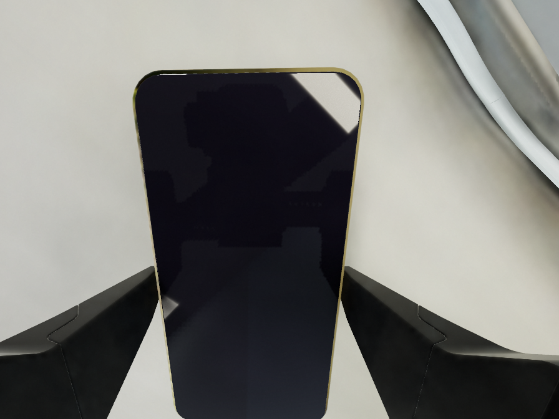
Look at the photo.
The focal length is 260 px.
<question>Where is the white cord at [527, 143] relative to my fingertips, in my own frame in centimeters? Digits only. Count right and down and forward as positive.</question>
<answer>[15.5, -5.3, 5.0]</answer>
